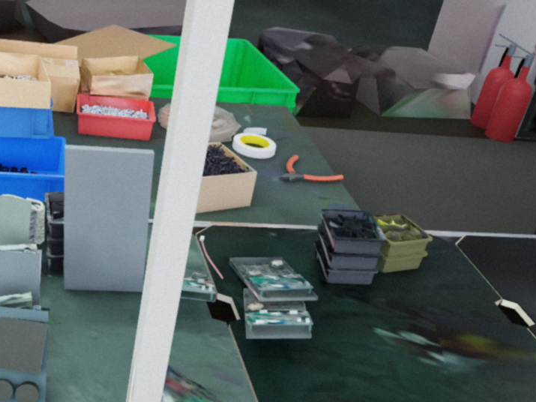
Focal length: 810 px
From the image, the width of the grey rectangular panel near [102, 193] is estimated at 14 centimetres.
